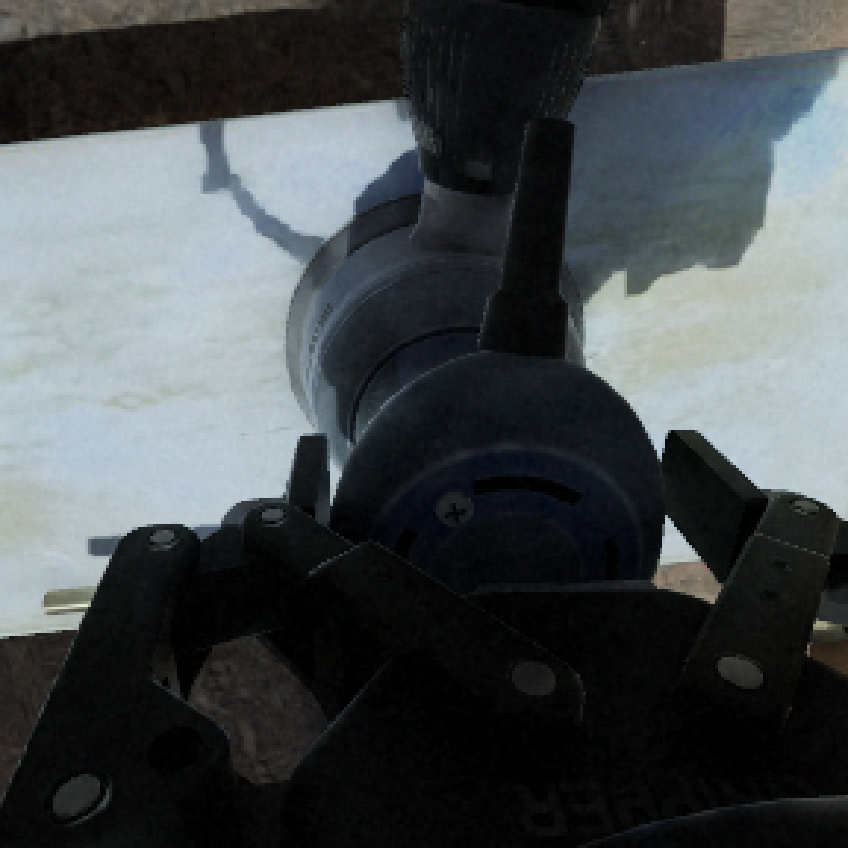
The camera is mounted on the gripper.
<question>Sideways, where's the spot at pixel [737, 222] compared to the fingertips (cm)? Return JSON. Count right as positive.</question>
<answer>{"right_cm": 11.1}</answer>
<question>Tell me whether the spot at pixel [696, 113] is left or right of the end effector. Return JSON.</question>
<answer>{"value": "right"}</answer>
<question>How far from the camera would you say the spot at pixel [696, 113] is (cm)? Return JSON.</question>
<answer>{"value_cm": 22.4}</answer>
